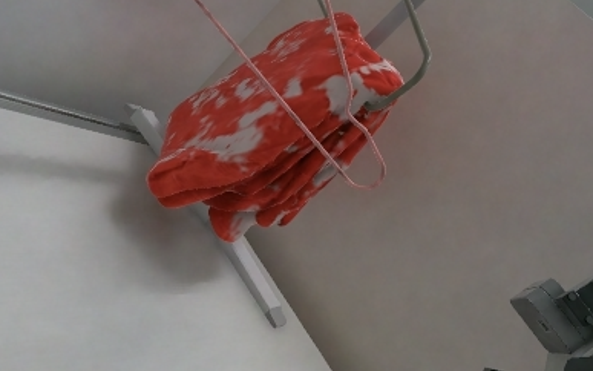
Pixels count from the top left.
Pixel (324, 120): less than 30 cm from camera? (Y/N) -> N
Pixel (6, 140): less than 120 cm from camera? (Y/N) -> Y
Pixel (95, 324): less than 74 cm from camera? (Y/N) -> Y
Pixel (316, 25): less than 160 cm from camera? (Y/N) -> Y
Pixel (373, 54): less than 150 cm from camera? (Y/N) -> Y
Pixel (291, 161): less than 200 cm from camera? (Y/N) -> Y
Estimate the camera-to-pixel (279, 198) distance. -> Approximately 66.4 cm
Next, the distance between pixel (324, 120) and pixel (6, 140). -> Approximately 33.5 cm
